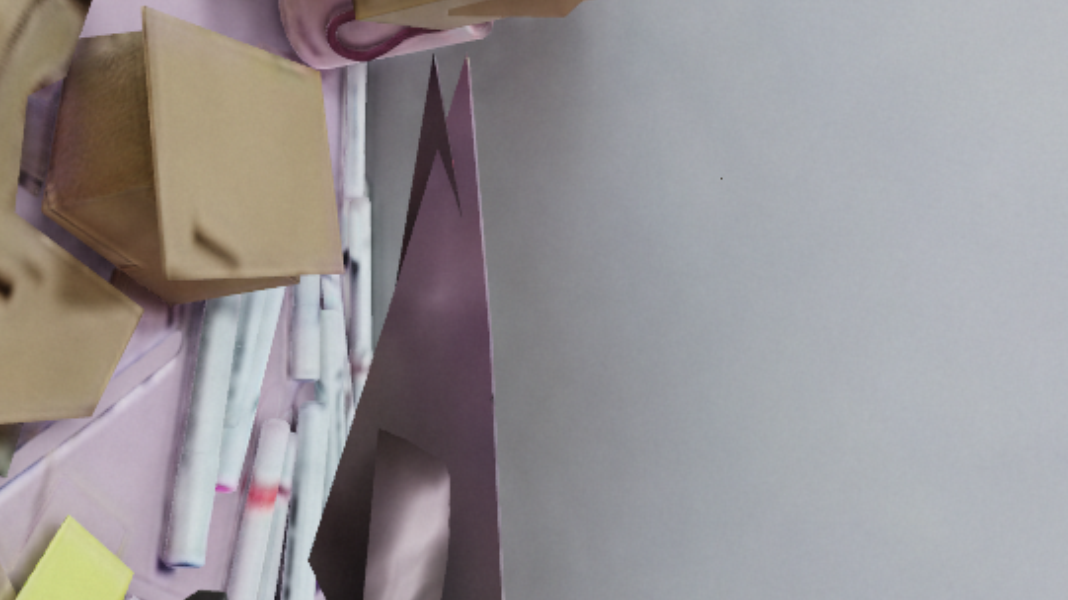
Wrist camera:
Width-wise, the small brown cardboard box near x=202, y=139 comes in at 0.117 m.
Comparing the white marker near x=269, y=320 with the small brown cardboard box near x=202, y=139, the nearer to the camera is the small brown cardboard box.
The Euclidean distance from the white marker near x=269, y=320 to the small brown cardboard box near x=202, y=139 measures 0.151 m.
